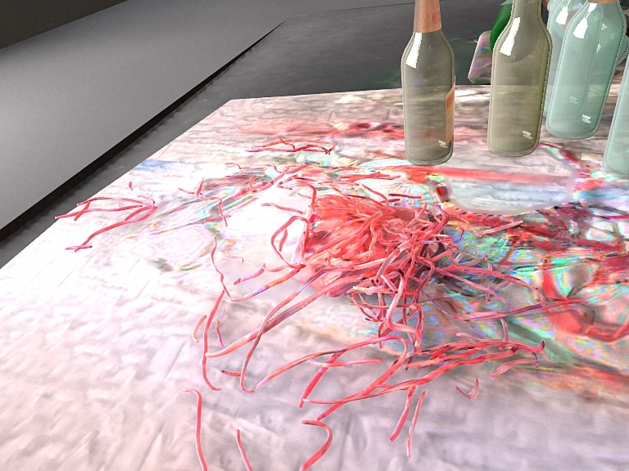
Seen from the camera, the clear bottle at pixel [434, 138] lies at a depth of 0.652 meters.
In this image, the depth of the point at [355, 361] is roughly 0.402 meters.
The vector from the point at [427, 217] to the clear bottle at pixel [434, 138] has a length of 0.144 meters.
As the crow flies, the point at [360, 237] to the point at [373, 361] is 0.170 meters.
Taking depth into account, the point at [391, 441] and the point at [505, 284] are 0.209 meters apart.
